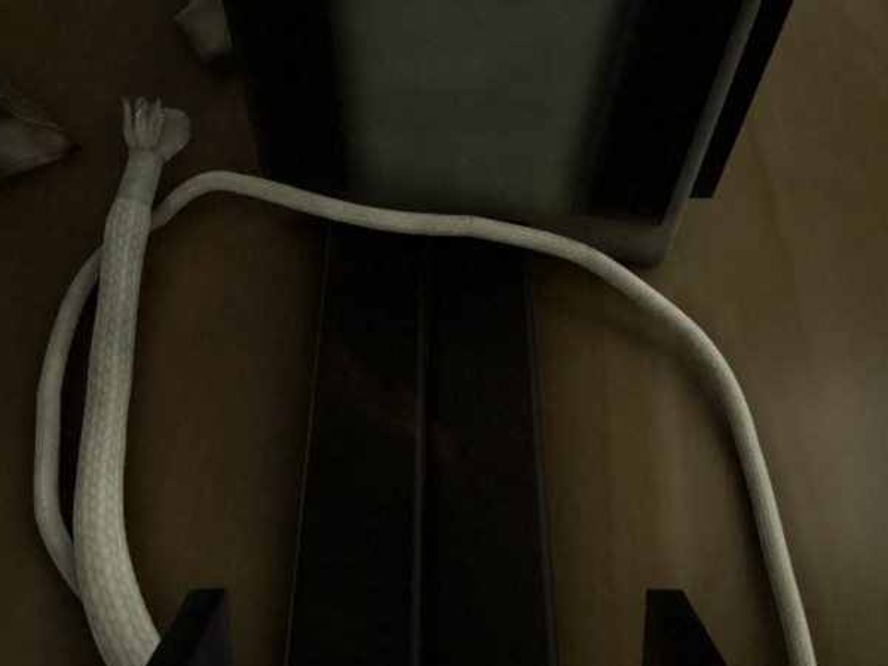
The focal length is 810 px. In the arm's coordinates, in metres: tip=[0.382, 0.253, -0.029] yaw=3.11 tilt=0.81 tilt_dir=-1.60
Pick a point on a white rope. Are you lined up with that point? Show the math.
White rope: at (97, 530)
Where the gripper would land if lowered straight down: (438, 618)
Error right in the picture ≈ -0.087 m
Error up in the picture ≈ 0.021 m
Picture right, in the arm's axes = (cos(yaw), sin(yaw)) = (cos(3.11), sin(3.11)) = (-1.000, 0.032)
Picture up, in the arm's axes = (-sin(yaw), cos(yaw)) = (-0.032, -1.000)
Move = error right · picture right + error up · picture up = -0.087 · (-1.000, 0.032) + 0.021 · (-0.032, -1.000) = (0.086, -0.024) m
New position = tip + move = (0.382, 0.253) + (0.086, -0.024) = (0.468, 0.229) m
Length of the move = √(0.086² + (-0.024)²) = 0.089 m
Lined up (within 0.02 m)? 0.089 ≥ 0.02, so no
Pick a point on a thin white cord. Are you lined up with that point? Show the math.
Thin white cord: at (689, 333)
Where the gripper would land if lowered straight down: (438, 618)
Error right in the picture ≈ 0.077 m
Error up in the picture ≈ 0.087 m
Picture right, in the arm's axes = (cos(yaw), sin(yaw)) = (cos(3.11), sin(3.11)) = (-1.000, 0.032)
Picture up, in the arm's axes = (-sin(yaw), cos(yaw)) = (-0.032, -1.000)
Move = error right · picture right + error up · picture up = 0.077 · (-1.000, 0.032) + 0.087 · (-0.032, -1.000) = (-0.080, -0.085) m
New position = tip + move = (0.382, 0.253) + (-0.080, -0.085) = (0.302, 0.168) m
Length of the move = √((-0.080)² + (-0.085)²) = 0.117 m
Lined up (within 0.02 m)? 0.117 ≥ 0.02, so no
